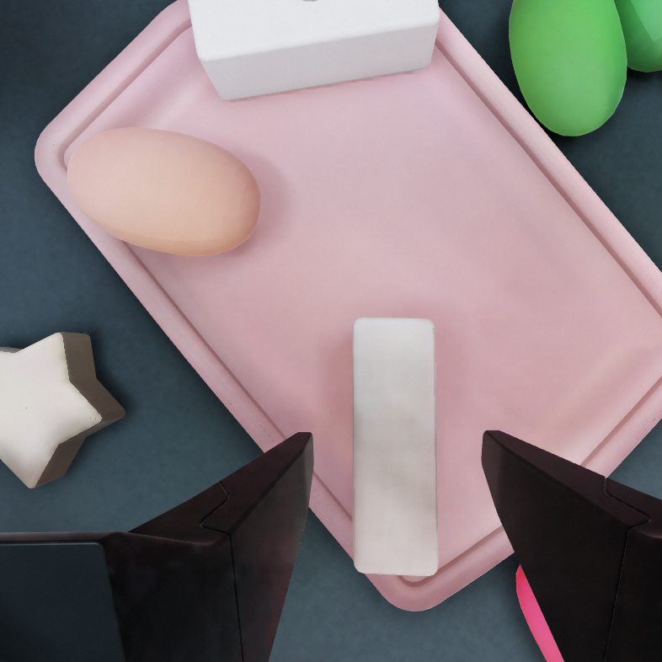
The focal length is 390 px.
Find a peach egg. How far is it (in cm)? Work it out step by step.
Pixel: (216, 189)
Opposite edges: (152, 249), (176, 132)
Apparent size = √((176 - 152)² + (249 - 132)²) = 119 px
Physical size ≈ 3.6 cm
Distance from the camera = focal length × physical size / apparent size = 390 × 3.6 / 119 = 11.8 cm
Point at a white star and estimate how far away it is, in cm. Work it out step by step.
Pixel: (11, 402)
Opposite edges: (23, 348), (46, 482)
Apparent size = √((46 - 23)² + (482 - 348)²) = 136 px
Physical size ≈ 4.8 cm
Distance from the camera = focal length × physical size / apparent size = 390 × 4.8 / 136 = 13.8 cm
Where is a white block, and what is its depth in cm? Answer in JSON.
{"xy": [286, 10], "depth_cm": 12.1}
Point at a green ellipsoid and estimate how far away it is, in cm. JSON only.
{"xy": [583, 53], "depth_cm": 12.4}
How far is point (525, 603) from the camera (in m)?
0.132
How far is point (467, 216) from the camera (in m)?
0.142
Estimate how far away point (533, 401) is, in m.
0.141
